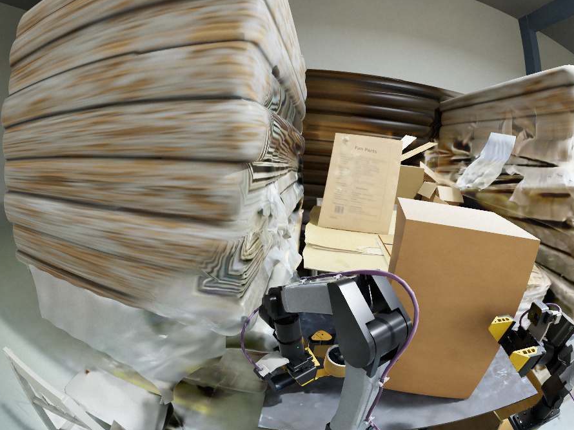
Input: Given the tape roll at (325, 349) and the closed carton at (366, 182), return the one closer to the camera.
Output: tape roll
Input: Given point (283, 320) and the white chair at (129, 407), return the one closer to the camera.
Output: point (283, 320)
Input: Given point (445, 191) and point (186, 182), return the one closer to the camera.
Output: point (186, 182)
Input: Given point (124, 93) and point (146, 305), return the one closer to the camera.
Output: point (124, 93)
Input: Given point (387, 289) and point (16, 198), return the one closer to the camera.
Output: point (387, 289)
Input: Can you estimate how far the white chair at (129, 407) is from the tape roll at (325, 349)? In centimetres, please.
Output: 81.0
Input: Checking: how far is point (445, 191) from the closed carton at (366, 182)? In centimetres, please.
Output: 109.5
